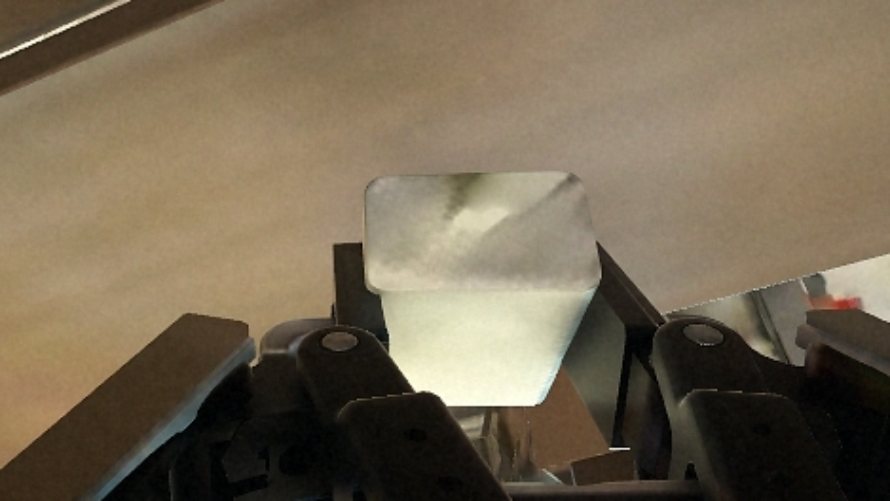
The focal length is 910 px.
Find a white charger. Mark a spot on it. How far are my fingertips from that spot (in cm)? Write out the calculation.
Where the fingertips would meet: pixel (457, 289), depth ~ 17.4 cm
White charger: pixel (511, 312), depth ~ 15.0 cm
Ahead = object depth - fingertip depth = 15.0 - 17.4 = -2.4 cm
Right of the fingertips ~ 0.5 cm
Down from the fingertips ~ 0.2 cm
Total distance = sqrt(ahead**2 + right**2 + down**2) = sqrt((-2.4)**2 + 0.5**2 + 0.2**2) = 2.5 cm
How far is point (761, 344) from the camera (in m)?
1.678
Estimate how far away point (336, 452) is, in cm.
10.7
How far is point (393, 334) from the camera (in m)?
0.156
